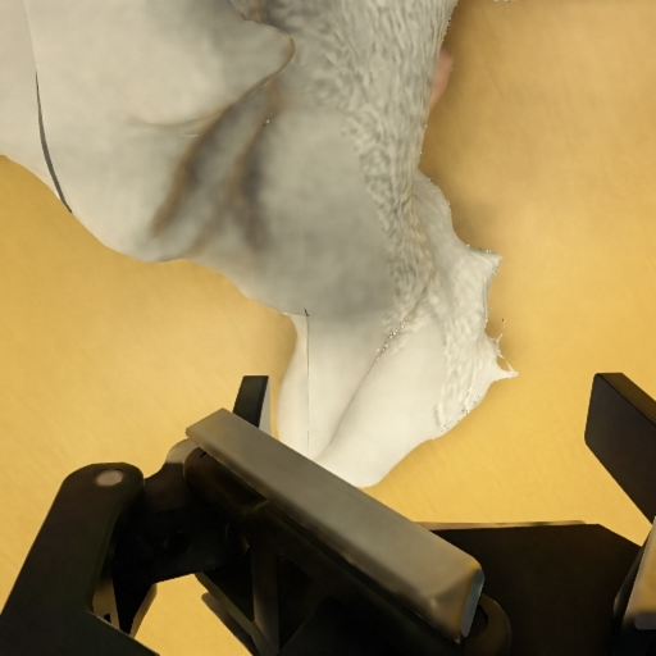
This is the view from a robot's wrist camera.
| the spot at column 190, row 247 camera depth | 14.3 centimetres |
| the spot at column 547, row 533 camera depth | 9.8 centimetres |
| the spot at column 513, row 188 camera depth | 23.1 centimetres |
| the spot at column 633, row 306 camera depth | 24.9 centimetres |
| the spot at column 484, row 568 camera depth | 9.1 centimetres |
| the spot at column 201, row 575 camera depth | 11.9 centimetres |
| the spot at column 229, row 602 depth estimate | 11.1 centimetres |
